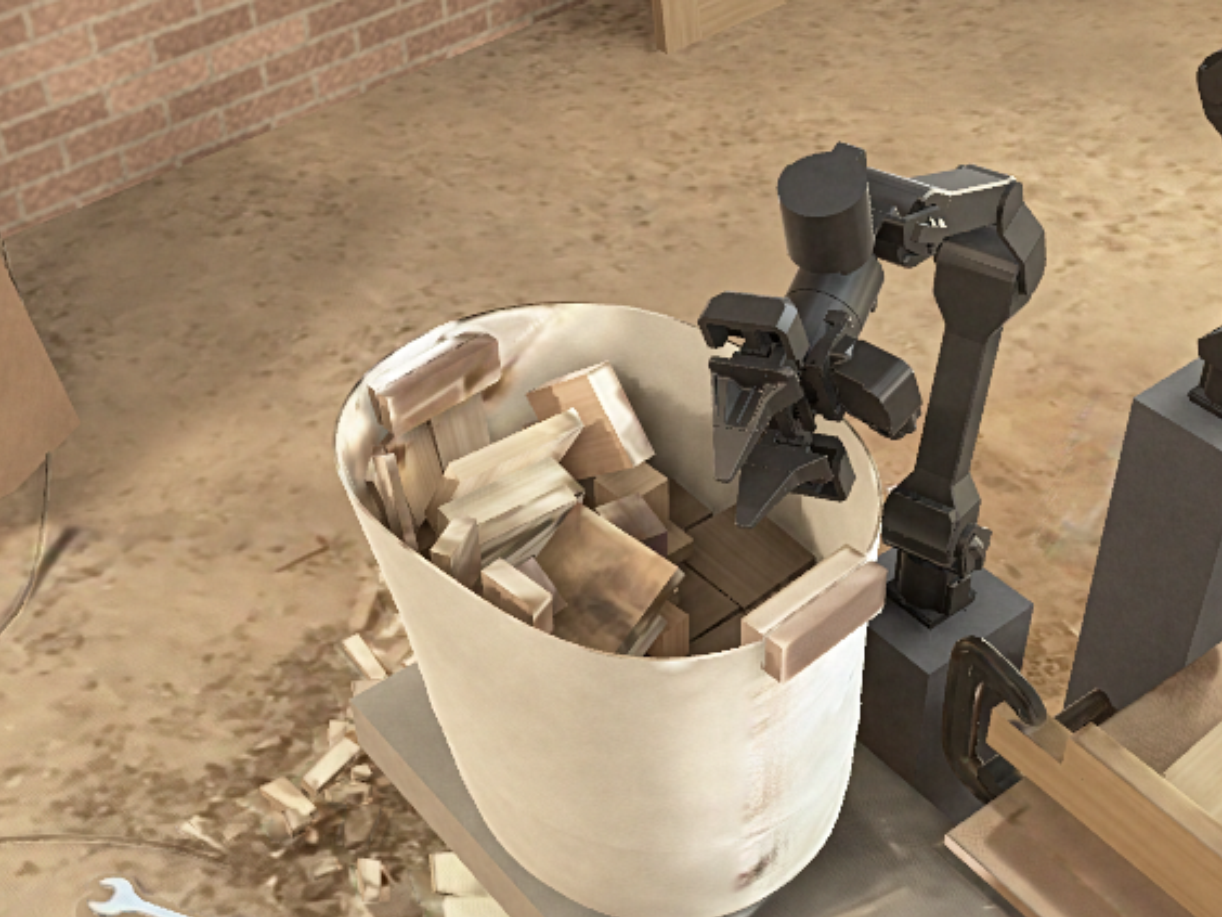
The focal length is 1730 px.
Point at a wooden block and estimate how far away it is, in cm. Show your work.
Location: (486, 471)
Opposite edges: (429, 502), (580, 422)
Apparent size = √((580 − 429)² + (502 − 422)²) = 171 px
True size ≈ 14.0 cm
Distance = focal length × true size ÷ apparent size = 1730 × 14.0 ÷ 171 = 141.6 cm
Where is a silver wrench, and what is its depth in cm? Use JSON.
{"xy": [124, 894], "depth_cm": 245.5}
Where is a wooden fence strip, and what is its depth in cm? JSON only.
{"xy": [1132, 803], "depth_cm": 137.8}
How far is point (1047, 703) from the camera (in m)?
2.625
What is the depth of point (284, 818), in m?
2.454
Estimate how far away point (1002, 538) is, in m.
2.893
